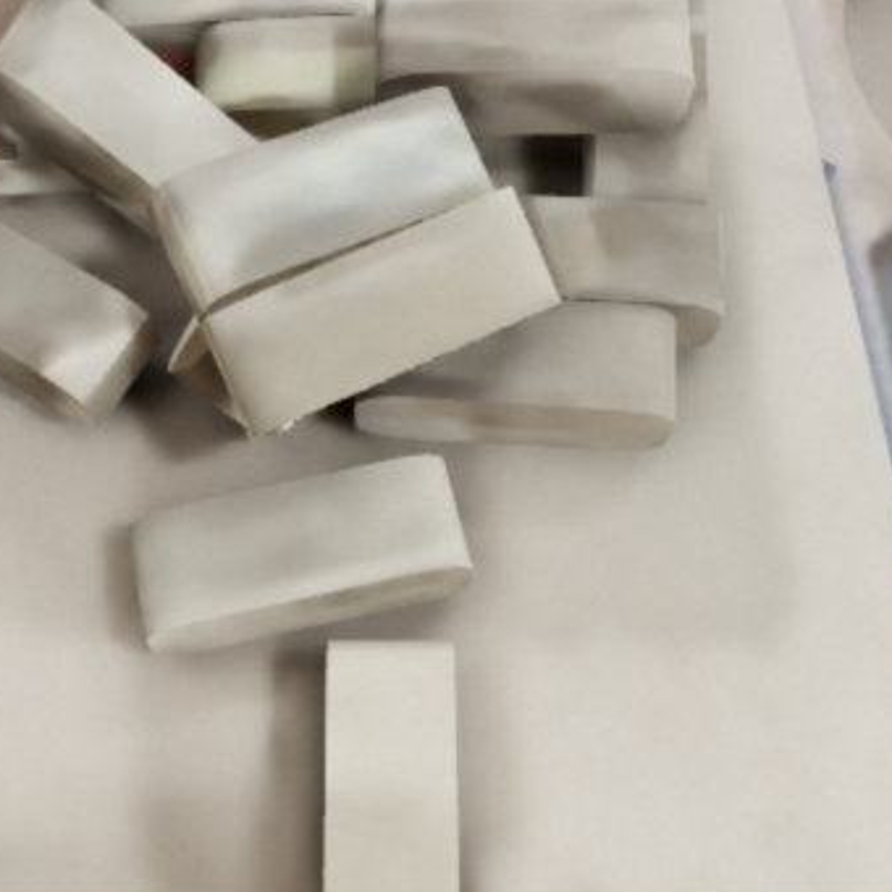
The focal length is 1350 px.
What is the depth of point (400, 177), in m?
0.249
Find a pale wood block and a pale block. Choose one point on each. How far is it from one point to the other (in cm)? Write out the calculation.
Pale wood block: pixel (418, 853), depth ≈ 23.2 cm
Pale block: pixel (599, 59), depth ≈ 26.0 cm
Offset in the image plane ≈ 15.1 cm
Depth offset = 26.0 - 23.2 = 2.8 cm
Distance = sqrt(offset in the image plane^2 + depth offset^2) = sqrt(15.1^2 + 2.8^2) = 15.4 cm
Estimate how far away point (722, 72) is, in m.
0.307
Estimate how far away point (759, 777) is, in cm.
25.4
